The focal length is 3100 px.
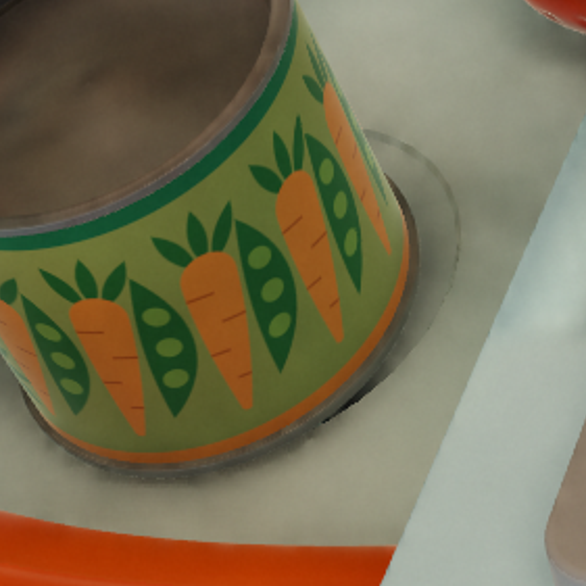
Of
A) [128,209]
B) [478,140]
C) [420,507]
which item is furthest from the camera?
[478,140]

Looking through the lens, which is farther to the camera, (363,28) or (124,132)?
(363,28)

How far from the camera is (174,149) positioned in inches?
16.83

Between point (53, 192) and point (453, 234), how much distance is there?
7.0 centimetres

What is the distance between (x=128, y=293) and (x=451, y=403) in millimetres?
52

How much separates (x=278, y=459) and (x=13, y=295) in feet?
0.16

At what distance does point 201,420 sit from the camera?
17.56 inches

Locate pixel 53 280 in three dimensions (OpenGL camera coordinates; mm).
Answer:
(-33, 2, -425)

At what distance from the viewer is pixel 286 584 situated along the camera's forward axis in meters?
0.40

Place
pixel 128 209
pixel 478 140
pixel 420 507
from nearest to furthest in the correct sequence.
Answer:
pixel 420 507, pixel 128 209, pixel 478 140

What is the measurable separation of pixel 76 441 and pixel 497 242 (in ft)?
0.23

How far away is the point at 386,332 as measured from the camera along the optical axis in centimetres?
45.6

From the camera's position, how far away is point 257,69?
420mm

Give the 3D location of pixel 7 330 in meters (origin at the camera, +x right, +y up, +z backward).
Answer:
(-0.041, -0.005, -0.442)

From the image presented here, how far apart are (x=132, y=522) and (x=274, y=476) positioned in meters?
0.02

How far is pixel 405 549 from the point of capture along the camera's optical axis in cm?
35.6

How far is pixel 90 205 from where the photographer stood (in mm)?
414

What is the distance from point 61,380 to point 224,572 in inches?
2.10

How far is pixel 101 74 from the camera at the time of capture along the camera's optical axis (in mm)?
441

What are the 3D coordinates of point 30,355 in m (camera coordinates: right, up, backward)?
(-0.038, -0.009, -0.444)

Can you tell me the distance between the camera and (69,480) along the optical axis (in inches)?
18.29

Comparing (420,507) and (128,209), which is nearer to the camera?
(420,507)

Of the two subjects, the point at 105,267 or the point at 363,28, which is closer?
the point at 105,267
